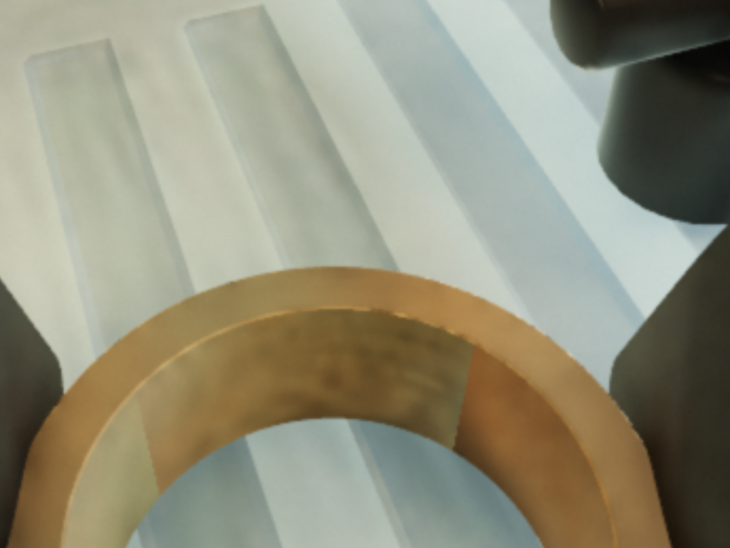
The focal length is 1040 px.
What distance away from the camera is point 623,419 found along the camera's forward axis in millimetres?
68

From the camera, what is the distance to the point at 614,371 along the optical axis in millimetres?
74

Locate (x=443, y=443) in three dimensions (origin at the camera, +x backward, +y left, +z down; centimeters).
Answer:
(-8.3, -0.6, 1.3)

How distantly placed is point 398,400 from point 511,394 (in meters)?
0.01

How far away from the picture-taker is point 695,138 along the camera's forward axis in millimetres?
90

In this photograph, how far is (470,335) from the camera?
0.07 metres

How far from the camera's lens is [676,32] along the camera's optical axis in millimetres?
82

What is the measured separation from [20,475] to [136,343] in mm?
12

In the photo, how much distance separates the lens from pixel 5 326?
0.196 feet

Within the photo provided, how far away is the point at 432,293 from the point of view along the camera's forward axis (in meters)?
0.07

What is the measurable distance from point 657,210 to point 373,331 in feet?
0.12

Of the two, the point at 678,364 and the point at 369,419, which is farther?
the point at 369,419

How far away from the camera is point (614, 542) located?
63 millimetres

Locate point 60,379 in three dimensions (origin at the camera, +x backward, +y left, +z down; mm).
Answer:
(-73, 21, 7)

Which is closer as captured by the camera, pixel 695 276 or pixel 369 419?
pixel 695 276
